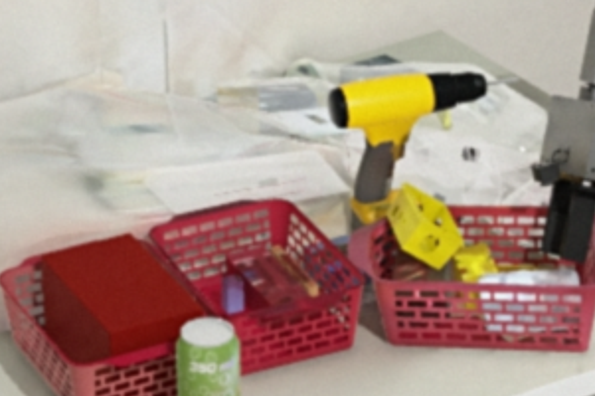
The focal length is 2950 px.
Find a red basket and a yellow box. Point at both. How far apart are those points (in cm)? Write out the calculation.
Red basket: pixel (257, 353), depth ≈ 324.5 cm
Yellow box: pixel (418, 224), depth ≈ 324.5 cm
Offset across the image ≈ 22.6 cm
Depth offset = 324.5 - 324.5 = 0.0 cm
Distance = √(offset across the image² + depth offset²) = √(22.6² + 0.0²) = 22.6 cm
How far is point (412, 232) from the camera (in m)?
3.250
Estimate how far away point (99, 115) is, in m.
3.610
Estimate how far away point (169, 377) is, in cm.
313.7
